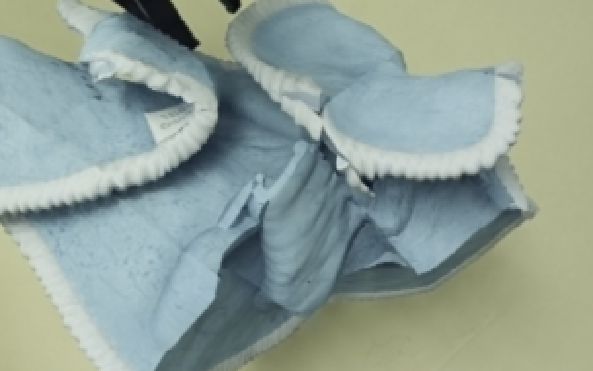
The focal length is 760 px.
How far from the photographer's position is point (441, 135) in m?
0.28

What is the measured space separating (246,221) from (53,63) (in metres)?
0.10

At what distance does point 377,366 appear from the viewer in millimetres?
496

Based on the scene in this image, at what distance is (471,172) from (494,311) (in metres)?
0.27

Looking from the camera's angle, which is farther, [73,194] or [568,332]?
[568,332]

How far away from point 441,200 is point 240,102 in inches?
3.64

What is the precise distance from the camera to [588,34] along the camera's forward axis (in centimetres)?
57.4

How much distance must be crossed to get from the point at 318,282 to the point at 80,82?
0.404 ft

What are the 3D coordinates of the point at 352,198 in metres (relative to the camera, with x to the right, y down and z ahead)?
(0.021, 0.005, 0.303)

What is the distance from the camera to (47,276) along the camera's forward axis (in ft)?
0.87

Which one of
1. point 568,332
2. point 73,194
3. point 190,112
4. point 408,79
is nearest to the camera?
point 73,194

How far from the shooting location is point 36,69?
28.2cm

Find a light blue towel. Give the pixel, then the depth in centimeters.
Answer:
(114,223), 26.9 centimeters

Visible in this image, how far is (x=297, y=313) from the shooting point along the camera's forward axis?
319 millimetres

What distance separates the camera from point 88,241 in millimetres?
270

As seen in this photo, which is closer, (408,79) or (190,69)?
(190,69)

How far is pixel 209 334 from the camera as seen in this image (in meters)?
0.30

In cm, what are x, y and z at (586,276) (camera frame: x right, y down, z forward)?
(19.2, 6.1, 52.6)
